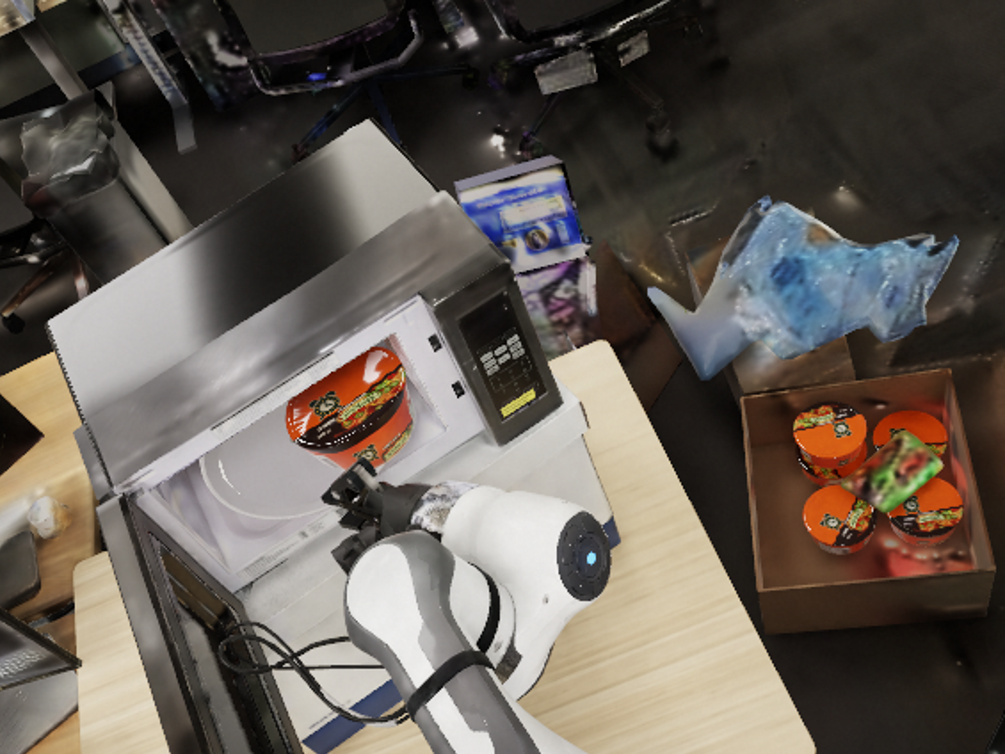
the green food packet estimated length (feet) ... 0.6
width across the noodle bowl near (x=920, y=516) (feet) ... 0.5
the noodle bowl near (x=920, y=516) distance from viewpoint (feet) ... 6.7
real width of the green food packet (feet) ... 0.4
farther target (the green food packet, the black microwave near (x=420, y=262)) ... green food packet
